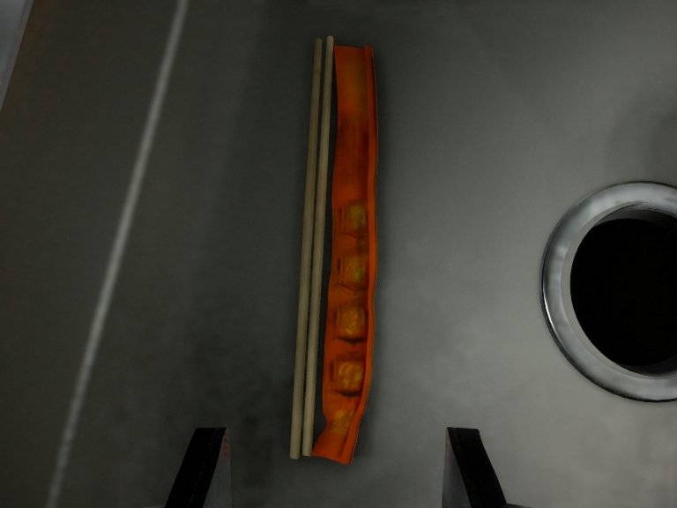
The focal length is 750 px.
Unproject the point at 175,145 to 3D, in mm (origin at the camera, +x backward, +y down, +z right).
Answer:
(-402, -58, -87)

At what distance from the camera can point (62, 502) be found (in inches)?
14.64

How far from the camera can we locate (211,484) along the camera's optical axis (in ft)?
0.469

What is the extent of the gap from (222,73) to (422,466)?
233mm

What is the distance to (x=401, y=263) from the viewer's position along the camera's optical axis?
398 mm

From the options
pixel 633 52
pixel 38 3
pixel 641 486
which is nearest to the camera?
pixel 38 3

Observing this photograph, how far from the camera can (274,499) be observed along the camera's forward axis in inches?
14.83

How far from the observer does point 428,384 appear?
389 millimetres

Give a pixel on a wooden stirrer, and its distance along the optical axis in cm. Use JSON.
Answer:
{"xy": [327, 96], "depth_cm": 40.5}

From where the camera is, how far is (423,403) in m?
0.387

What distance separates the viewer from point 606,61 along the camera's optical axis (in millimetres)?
418

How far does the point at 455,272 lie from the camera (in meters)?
0.399

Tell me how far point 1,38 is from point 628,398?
0.331m

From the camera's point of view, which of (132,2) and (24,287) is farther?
(132,2)

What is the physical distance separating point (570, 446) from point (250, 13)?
28.7 cm

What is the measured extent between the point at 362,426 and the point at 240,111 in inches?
7.03

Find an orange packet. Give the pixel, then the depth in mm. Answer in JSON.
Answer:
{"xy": [355, 366], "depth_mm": 384}

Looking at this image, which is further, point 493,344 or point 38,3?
point 493,344

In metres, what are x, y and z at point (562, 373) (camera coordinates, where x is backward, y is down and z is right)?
(-0.392, 0.062, 0.117)
